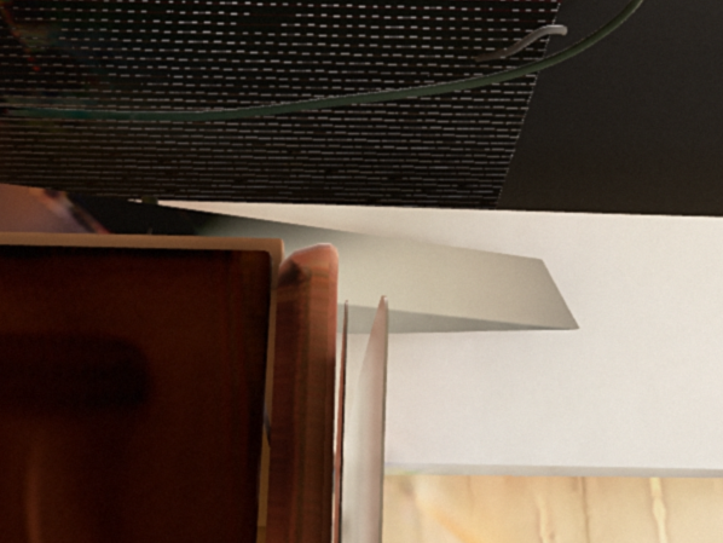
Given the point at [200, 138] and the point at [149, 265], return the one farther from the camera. The point at [200, 138].
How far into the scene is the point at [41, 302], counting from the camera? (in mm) 294 millimeters.
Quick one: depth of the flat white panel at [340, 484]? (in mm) 279 millimeters.
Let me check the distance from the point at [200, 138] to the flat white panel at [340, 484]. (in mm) 644 millimeters.
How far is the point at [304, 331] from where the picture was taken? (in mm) 284 millimeters.
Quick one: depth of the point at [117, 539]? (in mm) 264 millimeters.
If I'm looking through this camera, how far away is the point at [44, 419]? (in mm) 278 millimeters.
